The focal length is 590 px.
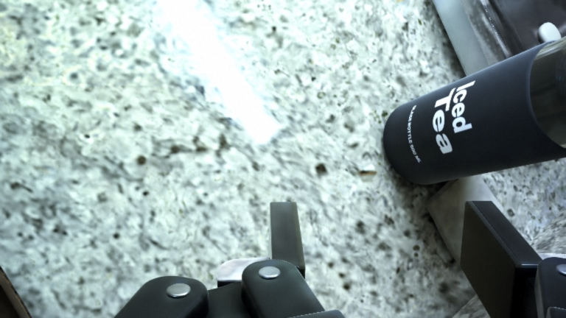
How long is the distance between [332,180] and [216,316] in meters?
0.353

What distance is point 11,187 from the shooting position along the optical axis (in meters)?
0.390

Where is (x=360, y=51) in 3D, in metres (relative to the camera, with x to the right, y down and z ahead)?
(0.064, -0.089, 0.493)

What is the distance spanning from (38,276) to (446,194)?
31.2 cm

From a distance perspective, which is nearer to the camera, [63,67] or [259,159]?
[63,67]

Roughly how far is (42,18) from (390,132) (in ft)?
0.889

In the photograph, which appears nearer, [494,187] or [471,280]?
[471,280]

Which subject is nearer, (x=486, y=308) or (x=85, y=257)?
(x=486, y=308)

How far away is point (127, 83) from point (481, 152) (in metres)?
0.248

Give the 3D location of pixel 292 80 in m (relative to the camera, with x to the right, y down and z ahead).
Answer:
(0.008, -0.062, 0.469)

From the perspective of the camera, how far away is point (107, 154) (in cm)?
41.3

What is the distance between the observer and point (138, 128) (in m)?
0.423

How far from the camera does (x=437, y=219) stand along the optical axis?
1.585 feet

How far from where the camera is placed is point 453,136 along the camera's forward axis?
39.8cm

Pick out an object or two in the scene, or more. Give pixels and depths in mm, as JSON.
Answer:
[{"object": "black bottle", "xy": [502, 97], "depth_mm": 351}]

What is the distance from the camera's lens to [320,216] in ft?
1.505

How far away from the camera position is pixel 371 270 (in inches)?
18.35

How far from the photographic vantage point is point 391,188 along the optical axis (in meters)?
0.483
